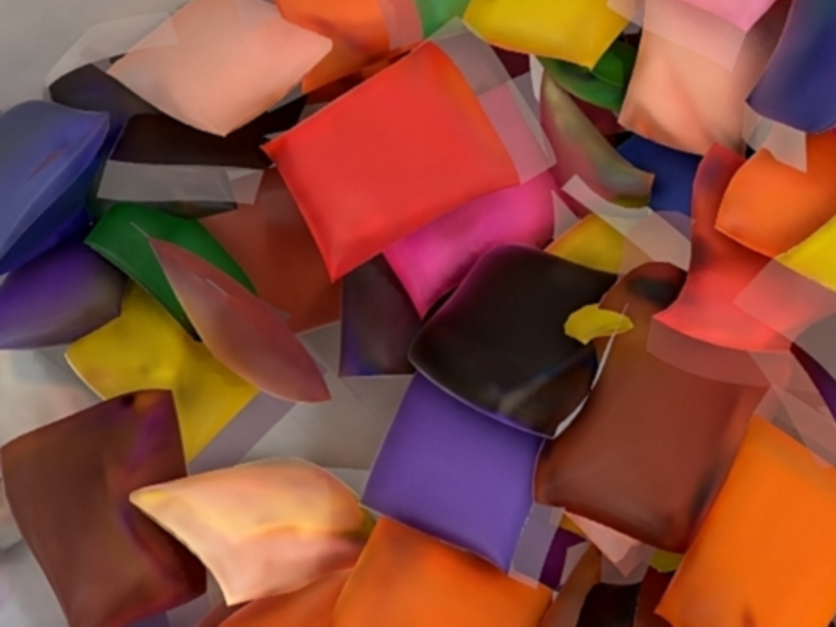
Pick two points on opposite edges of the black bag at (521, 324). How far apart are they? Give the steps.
True size: about 5.0 cm
Edge pixels: (479, 411), (556, 255)
Size in the image = sqrt((556 - 479)^2 + (411 - 255)^2) = 174 px
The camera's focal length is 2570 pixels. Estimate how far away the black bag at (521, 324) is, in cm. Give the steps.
Depth = focal length * true size / size in the image = 2570 * 5.0 / 174 = 73.9 cm
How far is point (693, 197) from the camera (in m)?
0.70
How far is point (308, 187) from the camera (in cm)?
73.6
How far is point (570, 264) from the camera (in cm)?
72.0
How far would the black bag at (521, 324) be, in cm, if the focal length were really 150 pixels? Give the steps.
Depth = focal length * true size / size in the image = 150 * 5.0 / 174 = 4.3 cm
